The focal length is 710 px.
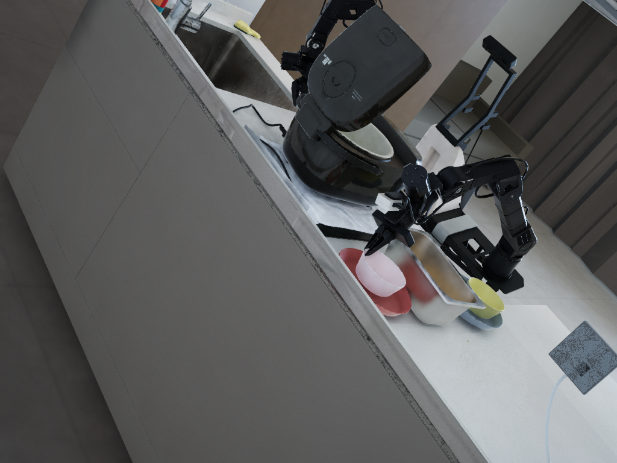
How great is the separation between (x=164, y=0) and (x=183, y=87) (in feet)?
1.129

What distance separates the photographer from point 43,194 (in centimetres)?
234.7

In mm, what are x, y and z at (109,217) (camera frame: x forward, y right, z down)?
(2083, -580, -40)

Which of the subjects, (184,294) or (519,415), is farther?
(184,294)

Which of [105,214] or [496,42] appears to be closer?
[496,42]

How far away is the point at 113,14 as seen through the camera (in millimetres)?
2157

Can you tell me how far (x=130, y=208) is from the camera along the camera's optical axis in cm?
202.0

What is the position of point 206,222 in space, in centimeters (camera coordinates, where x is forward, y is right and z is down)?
(180.0, -25.8, -2.4)

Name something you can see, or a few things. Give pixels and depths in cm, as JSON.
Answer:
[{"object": "black rice cooker", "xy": [378, 58], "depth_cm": 164.2}, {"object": "pale pink bowl", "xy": [381, 269], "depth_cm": 162.4}]

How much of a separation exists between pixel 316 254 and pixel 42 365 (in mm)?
934

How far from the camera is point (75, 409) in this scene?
6.373ft

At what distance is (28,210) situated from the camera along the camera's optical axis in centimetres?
240.5

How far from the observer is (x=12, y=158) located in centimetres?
250.8

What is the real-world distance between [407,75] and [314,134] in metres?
0.263

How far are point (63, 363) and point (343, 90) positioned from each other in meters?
1.118

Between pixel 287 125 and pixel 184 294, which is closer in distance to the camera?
pixel 184 294

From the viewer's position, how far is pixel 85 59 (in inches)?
88.22

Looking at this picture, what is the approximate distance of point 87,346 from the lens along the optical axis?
6.917 ft
